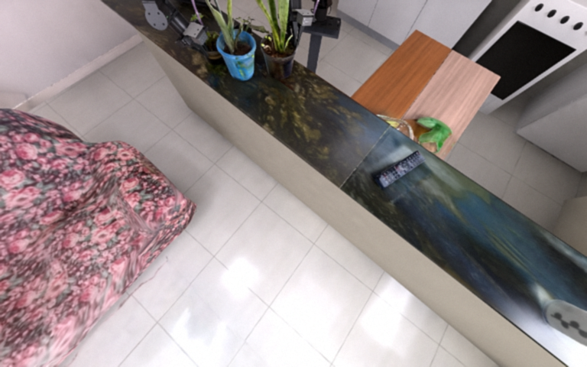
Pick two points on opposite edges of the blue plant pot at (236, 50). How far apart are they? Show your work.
Physical span ≈ 12.1 cm
Opposite edges: (216, 45), (244, 30)
Span in the image = √((244 − 216)² + (45 − 30)²) = 32 px
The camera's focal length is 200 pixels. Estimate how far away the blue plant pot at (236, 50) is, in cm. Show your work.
Distance = focal length × physical span / span in the image = 200 × 12.1 / 32 = 75.6 cm
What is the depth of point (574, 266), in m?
0.633
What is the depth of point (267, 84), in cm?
81.3
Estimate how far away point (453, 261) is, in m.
0.622
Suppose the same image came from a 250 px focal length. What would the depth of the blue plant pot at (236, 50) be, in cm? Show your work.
Distance = focal length × physical span / span in the image = 250 × 12.1 / 32 = 94.5 cm
